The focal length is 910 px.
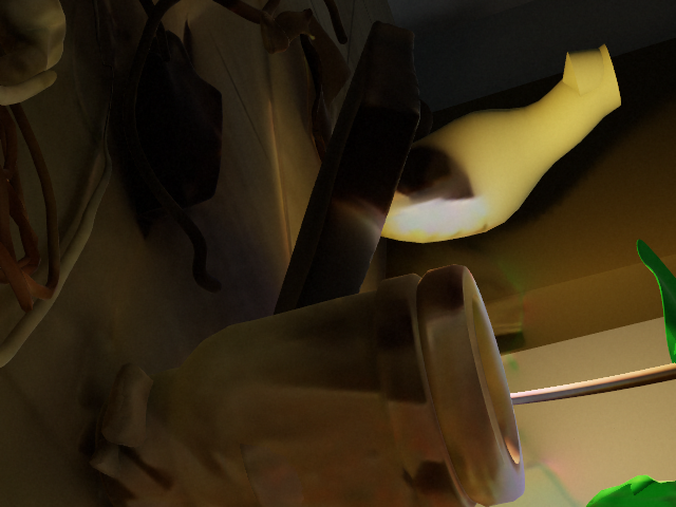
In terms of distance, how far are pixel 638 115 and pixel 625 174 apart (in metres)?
0.138

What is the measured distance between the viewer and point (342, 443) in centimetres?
34.1

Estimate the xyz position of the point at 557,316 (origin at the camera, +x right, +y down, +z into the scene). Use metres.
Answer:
(0.231, 0.066, 0.962)

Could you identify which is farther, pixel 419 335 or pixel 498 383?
pixel 498 383

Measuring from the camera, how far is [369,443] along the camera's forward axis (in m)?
0.339

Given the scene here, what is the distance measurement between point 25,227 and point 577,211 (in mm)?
801

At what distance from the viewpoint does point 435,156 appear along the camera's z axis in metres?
0.864

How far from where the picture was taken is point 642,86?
1.217 metres

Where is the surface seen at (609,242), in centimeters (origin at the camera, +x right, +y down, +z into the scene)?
(28.7, -1.2, 96.5)

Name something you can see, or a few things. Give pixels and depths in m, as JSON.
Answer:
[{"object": "dark cable", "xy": [169, 205], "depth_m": 0.427}, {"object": "black box", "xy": [361, 207], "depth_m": 0.454}, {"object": "pale yellow vase", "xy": [473, 174], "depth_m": 0.854}]

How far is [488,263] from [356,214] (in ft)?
1.900

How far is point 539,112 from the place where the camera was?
0.871m

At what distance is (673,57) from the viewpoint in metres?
1.251

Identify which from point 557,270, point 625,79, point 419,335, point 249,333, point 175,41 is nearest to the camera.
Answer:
point 419,335

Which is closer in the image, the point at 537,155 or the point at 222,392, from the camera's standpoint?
the point at 222,392

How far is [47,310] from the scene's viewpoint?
355mm

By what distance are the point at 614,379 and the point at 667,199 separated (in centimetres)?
56.0

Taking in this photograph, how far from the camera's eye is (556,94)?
0.866m
